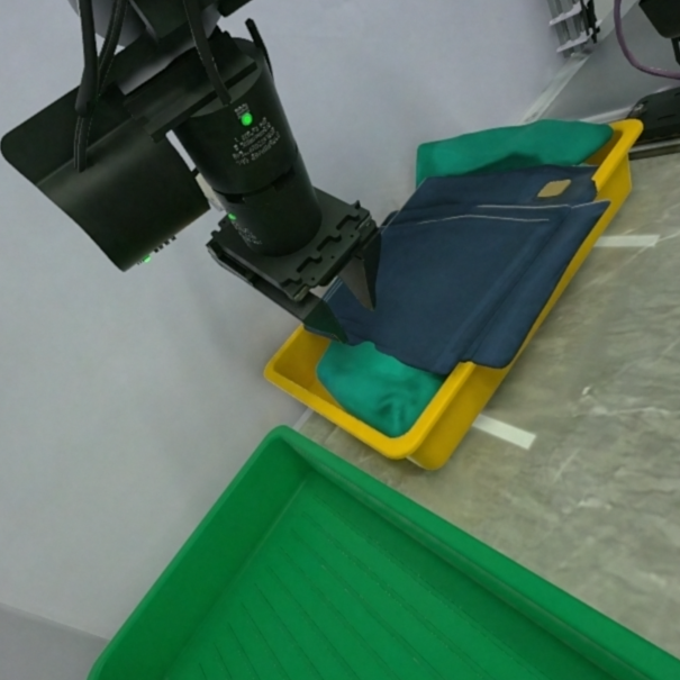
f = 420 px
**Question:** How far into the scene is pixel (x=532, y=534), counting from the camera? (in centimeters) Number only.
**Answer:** 26.5

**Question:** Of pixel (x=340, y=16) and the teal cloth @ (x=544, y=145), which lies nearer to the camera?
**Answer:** teal cloth @ (x=544, y=145)

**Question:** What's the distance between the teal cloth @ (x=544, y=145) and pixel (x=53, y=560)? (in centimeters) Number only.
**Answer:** 63.8

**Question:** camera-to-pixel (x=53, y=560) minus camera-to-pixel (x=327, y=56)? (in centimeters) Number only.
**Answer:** -7.0

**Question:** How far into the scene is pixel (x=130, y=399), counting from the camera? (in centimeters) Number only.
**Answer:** 43.7

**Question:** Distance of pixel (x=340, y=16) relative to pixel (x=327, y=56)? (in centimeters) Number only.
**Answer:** 4.8

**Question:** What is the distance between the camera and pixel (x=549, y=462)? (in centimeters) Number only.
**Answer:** 28.8

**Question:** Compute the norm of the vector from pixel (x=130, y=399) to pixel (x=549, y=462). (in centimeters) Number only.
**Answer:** 38.9

